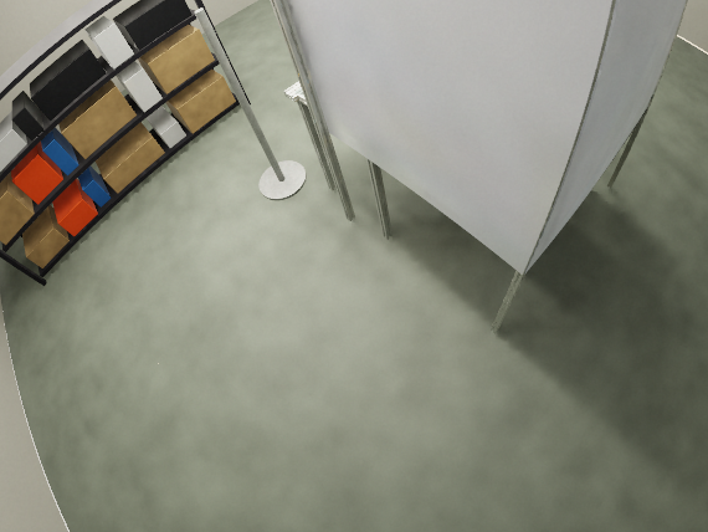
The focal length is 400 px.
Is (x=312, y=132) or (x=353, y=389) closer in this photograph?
(x=353, y=389)

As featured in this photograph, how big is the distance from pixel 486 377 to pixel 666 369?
3.264 ft

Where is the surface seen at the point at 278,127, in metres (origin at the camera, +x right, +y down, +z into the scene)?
(-0.550, -1.019, 2.768)

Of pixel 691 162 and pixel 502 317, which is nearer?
pixel 502 317

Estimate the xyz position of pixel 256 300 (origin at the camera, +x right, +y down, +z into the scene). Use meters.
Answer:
(-0.536, 0.190, 2.140)

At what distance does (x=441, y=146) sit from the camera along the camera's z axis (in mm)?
1120

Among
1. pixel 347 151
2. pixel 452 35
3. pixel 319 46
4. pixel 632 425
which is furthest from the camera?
pixel 347 151

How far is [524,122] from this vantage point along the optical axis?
2.584ft

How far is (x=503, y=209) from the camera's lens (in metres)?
1.092

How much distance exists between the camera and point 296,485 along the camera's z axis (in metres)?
1.654

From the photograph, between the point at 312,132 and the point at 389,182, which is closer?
the point at 312,132

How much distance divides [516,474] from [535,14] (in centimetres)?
171.9

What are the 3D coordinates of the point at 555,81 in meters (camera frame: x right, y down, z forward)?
(0.390, -0.350, 0.638)

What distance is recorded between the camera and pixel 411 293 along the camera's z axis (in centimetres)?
200.3

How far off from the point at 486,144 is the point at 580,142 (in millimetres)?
277

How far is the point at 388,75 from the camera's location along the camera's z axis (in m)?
1.059

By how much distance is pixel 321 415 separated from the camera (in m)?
1.795

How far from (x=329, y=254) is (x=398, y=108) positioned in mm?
1153

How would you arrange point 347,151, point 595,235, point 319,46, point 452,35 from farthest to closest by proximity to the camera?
point 347,151
point 595,235
point 319,46
point 452,35

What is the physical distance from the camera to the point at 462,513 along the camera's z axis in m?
1.475

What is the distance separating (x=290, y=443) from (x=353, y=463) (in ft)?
1.046

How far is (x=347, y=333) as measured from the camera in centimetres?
196.6

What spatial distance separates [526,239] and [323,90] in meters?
0.936
